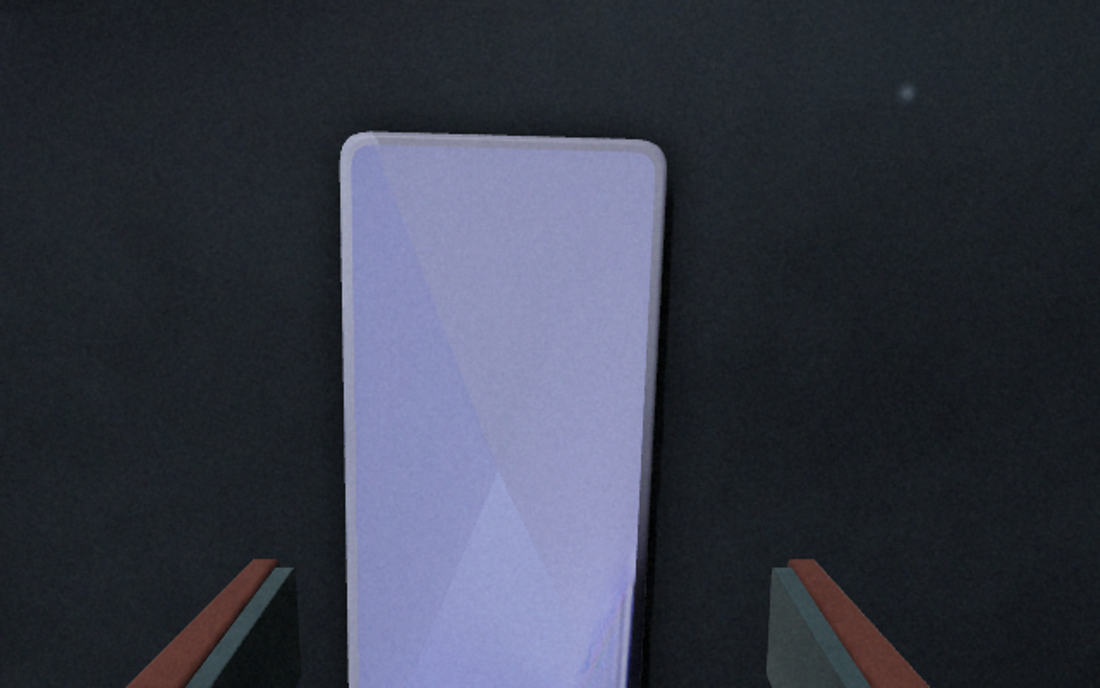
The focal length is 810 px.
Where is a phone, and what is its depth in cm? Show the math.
Position in the image: (446, 336)
Edges: (343, 410), (654, 410)
Apparent size = 654 - 343 = 311 px
Physical size ~ 7.2 cm
Distance = focal length * physical size / apparent size = 810 * 7.2 / 311 = 18.8 cm
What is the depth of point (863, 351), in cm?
19.3
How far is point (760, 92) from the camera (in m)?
0.183
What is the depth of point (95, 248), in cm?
18.8
